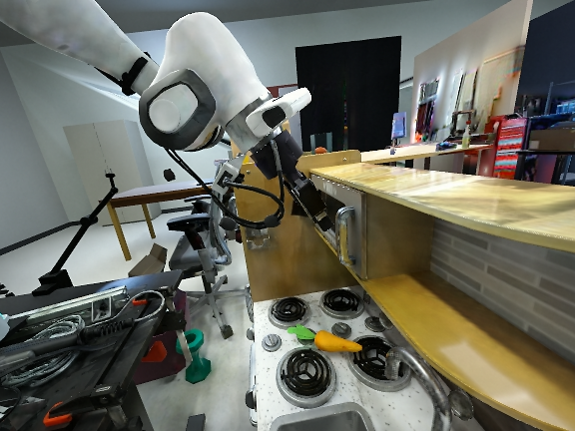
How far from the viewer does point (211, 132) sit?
349mm

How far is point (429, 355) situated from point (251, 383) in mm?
542

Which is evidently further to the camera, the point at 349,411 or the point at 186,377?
the point at 186,377

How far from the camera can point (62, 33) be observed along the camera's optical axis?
275 millimetres

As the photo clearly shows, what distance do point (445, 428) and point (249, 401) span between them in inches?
15.54

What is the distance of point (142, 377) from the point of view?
1078 millimetres

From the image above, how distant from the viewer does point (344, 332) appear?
0.606m

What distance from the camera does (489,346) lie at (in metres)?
0.283

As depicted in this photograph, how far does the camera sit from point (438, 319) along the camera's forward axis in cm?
32.6

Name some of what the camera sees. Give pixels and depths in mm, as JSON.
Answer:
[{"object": "green flared spool", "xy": [197, 339], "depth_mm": 1070}, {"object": "tap spout", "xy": [440, 419], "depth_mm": 295}, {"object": "grey cable", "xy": [11, 377], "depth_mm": 355}, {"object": "carrot plush toy", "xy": [337, 344], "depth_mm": 546}]

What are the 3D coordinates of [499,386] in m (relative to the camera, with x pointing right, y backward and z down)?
(0.205, -0.240, 0.168)

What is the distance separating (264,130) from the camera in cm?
30.2

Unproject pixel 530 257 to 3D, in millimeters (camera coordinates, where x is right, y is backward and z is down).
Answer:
(273, -281, 48)

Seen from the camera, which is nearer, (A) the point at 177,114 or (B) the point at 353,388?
(A) the point at 177,114

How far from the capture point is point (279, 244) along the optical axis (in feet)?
2.352

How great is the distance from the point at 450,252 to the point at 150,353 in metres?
0.756

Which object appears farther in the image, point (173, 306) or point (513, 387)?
point (173, 306)

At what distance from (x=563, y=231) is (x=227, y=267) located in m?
2.196
